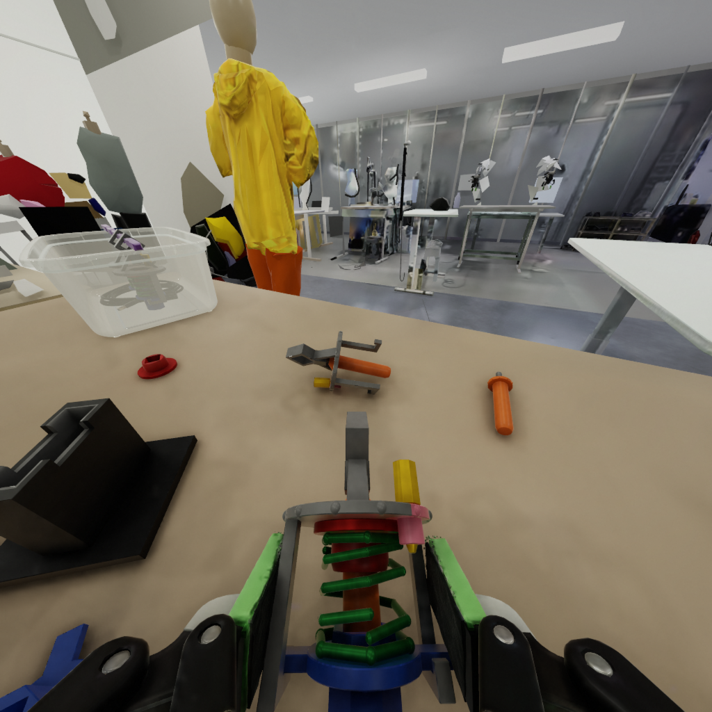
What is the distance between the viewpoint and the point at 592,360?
309 mm

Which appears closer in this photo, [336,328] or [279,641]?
[279,641]

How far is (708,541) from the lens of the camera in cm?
14.8

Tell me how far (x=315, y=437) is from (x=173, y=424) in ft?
0.453

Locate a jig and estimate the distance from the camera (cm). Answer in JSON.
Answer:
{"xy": [57, 530], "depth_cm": 12.6}

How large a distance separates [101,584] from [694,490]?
0.393 metres

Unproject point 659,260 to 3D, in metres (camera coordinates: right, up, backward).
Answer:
(1.073, 0.338, -0.837)

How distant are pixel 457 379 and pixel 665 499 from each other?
0.547ft

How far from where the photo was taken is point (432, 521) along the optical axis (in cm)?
15.7

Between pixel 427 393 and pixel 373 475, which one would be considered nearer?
pixel 373 475

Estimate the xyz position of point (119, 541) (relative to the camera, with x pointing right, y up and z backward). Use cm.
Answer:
(-14.2, -11.1, -14.2)

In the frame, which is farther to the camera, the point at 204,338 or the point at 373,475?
the point at 204,338

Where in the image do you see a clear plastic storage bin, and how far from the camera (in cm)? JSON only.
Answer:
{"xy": [123, 296], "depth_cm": 33.9}

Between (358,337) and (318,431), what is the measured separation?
6.99 inches

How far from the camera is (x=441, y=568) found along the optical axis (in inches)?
3.46

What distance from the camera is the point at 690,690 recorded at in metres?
0.103

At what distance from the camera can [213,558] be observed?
0.142 m

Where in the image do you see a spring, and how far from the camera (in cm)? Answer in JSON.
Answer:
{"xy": [401, 644], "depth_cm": 7.6}

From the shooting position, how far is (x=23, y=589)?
0.131 metres

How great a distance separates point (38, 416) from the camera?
234 millimetres
